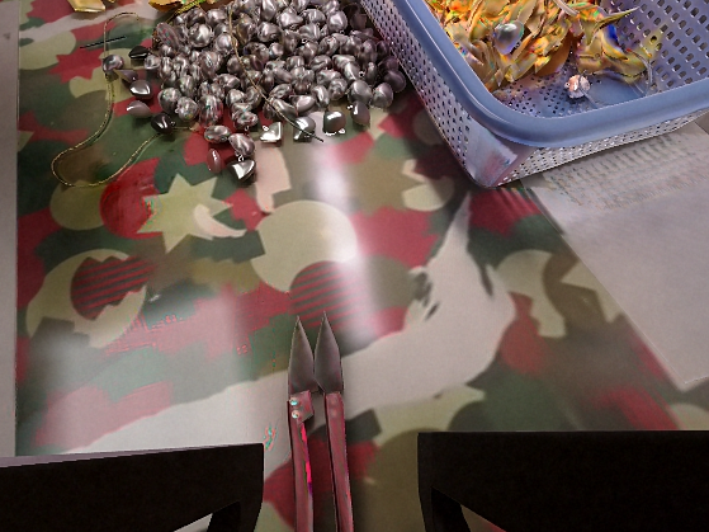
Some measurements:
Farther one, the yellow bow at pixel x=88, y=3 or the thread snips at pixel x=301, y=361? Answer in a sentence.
The yellow bow is the farther one.

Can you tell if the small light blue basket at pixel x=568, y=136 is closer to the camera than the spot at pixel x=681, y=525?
No.

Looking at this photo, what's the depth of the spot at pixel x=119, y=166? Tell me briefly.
Close to 20.0 centimeters.

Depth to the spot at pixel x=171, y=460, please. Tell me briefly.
Approximately 4.1 centimeters.

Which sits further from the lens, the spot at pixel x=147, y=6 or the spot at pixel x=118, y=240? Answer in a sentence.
My answer is the spot at pixel x=147, y=6.

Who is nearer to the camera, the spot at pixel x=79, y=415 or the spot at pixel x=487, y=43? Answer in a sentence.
The spot at pixel x=79, y=415 is in front.

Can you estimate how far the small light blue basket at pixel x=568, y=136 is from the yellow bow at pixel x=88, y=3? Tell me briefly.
roughly 35.6 centimeters

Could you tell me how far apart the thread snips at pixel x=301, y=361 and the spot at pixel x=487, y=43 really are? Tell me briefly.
Close to 21.5 centimeters.

